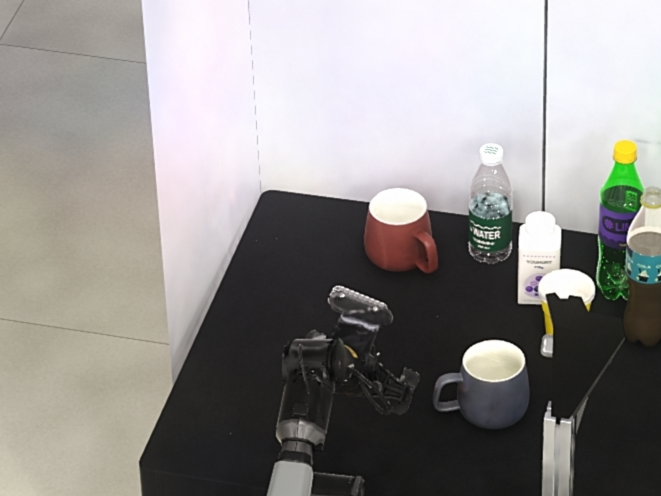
Compute the norm of the vector from the red brown cup at (397, 230) to point (335, 129). I need it in centimeters. -> approx. 20 cm
Compute the norm of the vector from point (91, 465) to the clear water bottle at (487, 188). I need it in centimeters. -> approx. 116 cm
Compute the norm of the vector from the blue gray cup at (497, 370) to the cola at (652, 320). I need it in centimeters. -> approx. 22 cm
Compute the norm of the vector from point (69, 448) to the white container at (542, 244). I need it in centimeters. -> approx. 125 cm
Compute the norm of the vector from point (95, 440) to point (258, 161). I need it in centimeters. -> approx. 90 cm
Compute the norm of the vector from point (248, 337) to point (141, 445). I need it in centimeters. -> approx. 99 cm
